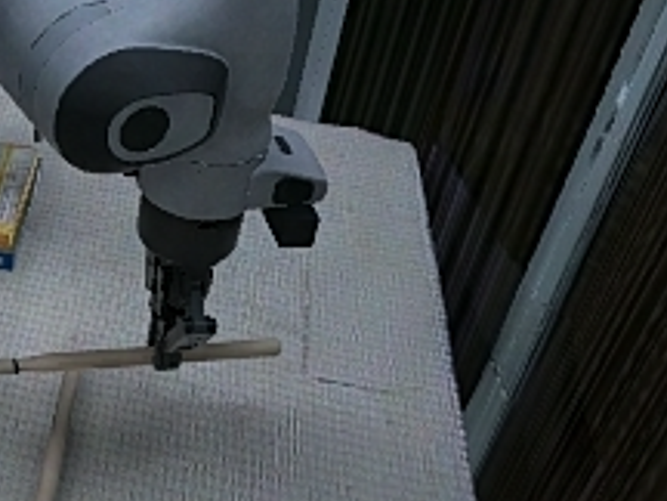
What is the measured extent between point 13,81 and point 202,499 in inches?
14.96

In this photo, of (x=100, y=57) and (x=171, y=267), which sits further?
(x=171, y=267)

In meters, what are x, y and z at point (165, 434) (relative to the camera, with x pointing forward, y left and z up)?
(0.859, 0.141, -0.151)

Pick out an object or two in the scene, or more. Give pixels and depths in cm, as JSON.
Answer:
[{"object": "plain wooden drumstick", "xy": [44, 487], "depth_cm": 77.1}]

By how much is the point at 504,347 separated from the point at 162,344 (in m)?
0.60

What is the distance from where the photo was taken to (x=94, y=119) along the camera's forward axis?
1.851 ft

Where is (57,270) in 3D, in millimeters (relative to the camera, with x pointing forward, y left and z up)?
(974, 266, -20)

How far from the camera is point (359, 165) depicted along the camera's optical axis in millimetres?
1230

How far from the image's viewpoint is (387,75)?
1.45 meters

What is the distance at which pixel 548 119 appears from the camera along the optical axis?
1.15m

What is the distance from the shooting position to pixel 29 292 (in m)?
0.94

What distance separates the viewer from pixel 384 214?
3.825ft

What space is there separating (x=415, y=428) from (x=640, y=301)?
25.2cm

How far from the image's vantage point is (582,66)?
3.589 feet

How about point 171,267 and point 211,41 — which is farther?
point 171,267

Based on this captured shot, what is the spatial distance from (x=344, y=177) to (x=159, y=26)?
0.64 meters

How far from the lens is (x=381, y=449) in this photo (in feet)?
2.98
